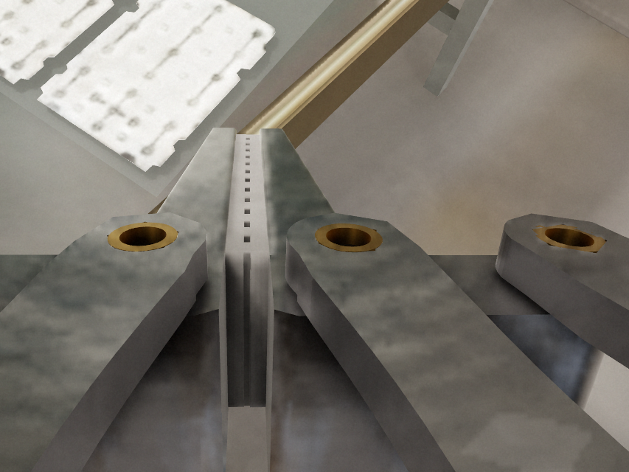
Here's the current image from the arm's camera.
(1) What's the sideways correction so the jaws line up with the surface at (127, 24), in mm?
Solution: left by 40 mm
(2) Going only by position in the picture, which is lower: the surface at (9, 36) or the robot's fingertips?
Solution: the robot's fingertips
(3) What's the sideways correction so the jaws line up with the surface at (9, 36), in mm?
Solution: left by 79 mm
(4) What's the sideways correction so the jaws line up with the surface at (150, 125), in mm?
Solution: left by 30 mm
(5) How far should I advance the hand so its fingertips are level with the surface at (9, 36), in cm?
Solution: approximately 8.5 cm
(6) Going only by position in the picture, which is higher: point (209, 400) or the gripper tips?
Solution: the gripper tips
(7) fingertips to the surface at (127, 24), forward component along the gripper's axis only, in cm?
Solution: approximately 9.0 cm
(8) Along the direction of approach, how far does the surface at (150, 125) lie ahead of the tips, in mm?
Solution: approximately 60 mm
